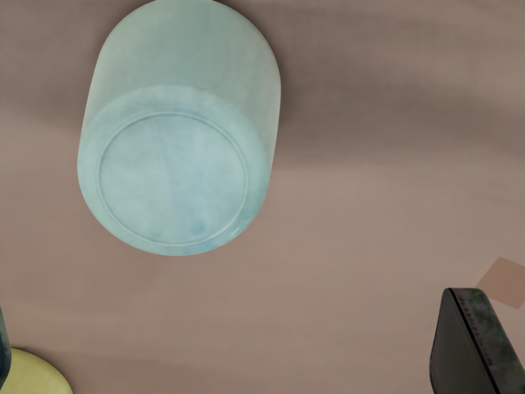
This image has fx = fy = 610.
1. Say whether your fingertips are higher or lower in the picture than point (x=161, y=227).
lower
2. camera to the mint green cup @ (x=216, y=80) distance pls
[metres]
around 0.181 m
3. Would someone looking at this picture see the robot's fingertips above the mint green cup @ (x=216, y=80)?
no
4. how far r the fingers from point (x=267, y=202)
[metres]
around 0.153 m
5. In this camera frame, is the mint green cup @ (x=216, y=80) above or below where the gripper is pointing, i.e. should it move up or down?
up
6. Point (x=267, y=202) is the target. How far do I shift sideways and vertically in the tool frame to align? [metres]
right by 0.012 m, down by 0.056 m
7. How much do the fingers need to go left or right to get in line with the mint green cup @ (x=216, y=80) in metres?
left by 0.004 m
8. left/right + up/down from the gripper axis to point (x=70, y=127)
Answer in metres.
left by 0.072 m, down by 0.018 m
